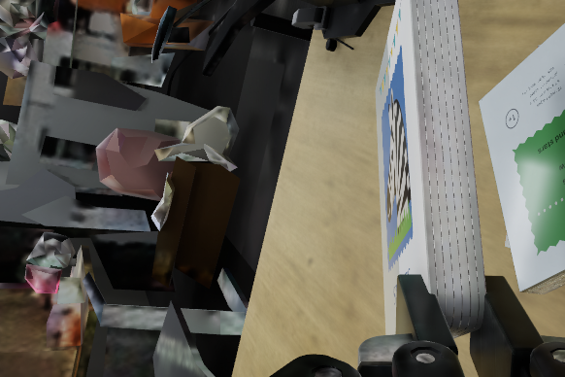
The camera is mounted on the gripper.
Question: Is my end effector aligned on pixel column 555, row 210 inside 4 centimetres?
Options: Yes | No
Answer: No

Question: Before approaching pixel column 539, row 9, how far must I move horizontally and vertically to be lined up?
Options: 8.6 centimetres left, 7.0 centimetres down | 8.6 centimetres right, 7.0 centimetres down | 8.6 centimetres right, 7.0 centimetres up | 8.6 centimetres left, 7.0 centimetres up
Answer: 8.6 centimetres right, 7.0 centimetres up

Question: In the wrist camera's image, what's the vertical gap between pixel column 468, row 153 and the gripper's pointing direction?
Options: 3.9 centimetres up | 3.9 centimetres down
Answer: 3.9 centimetres up

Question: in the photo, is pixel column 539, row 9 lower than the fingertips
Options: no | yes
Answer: no

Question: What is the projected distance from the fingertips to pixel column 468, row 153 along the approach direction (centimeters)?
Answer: 0.7 centimetres

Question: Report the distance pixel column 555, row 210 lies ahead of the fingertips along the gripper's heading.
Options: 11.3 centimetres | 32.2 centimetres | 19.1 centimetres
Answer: 11.3 centimetres

